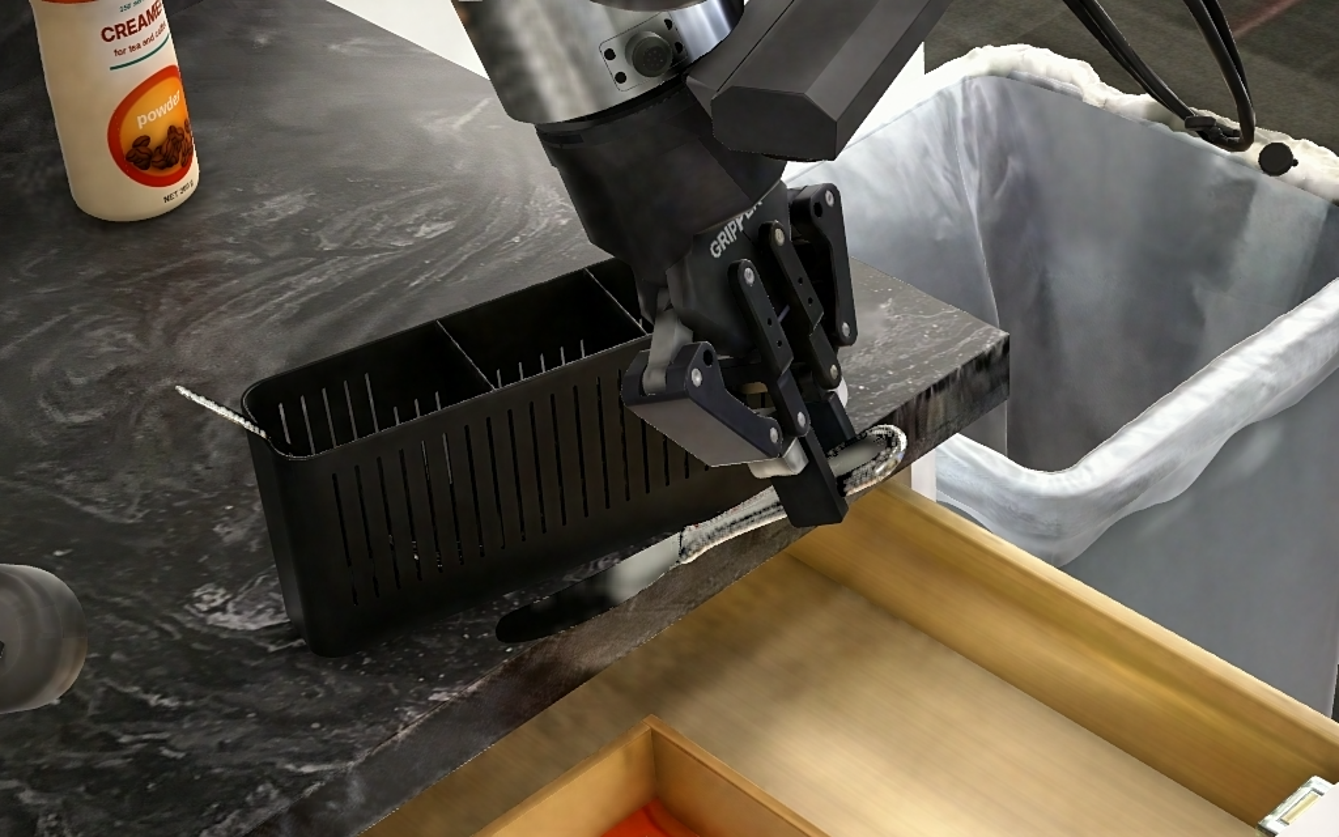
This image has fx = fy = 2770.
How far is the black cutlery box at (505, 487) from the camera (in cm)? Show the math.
Physical size ≈ 12.4 cm
Edges: (439, 317), (541, 580)
Apparent size = √((541 − 439)² + (580 − 317)²) = 282 px
Depth = focal length × physical size / apparent size = 2770 × 12.4 / 282 = 121.8 cm
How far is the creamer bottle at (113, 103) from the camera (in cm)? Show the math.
Physical size ≈ 6.8 cm
Edges: (53, 116), (182, 90)
Apparent size = √((182 − 53)² + (116 − 90)²) = 132 px
Depth = focal length × physical size / apparent size = 2770 × 6.8 / 132 = 142.7 cm
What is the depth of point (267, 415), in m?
1.167
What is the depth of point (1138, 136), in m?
1.810
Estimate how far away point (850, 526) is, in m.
1.401
